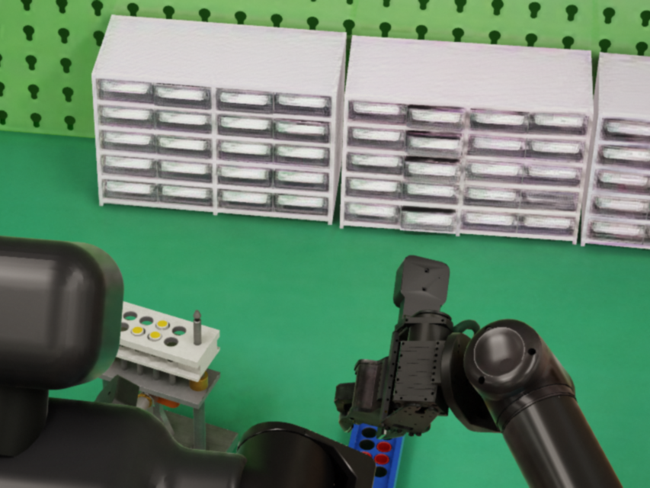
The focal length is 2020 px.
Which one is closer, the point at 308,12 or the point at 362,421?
the point at 362,421

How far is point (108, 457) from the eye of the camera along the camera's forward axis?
1614 millimetres

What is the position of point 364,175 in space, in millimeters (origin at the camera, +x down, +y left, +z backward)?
(-92, -54, -2730)

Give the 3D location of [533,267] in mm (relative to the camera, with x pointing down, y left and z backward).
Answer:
(31, -282, -2734)

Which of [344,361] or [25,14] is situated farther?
[25,14]

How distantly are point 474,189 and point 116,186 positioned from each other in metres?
0.494

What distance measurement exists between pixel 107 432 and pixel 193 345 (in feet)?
2.197

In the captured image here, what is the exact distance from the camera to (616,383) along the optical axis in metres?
2.559

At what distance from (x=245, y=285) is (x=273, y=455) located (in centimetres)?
103.9

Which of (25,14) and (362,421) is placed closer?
(362,421)

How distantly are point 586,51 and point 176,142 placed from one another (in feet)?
1.872

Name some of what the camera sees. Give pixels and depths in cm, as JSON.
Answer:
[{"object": "white tray", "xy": [184, 364], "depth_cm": 229.3}, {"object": "white drawer cabinet", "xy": [279, 136], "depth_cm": 270.4}]

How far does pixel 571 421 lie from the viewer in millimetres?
1809

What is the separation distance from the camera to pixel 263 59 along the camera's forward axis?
271.2 cm

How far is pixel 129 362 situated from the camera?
7.797ft

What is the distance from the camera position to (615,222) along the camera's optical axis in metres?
2.742

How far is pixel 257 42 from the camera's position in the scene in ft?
9.004

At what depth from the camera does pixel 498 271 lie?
2.725 meters
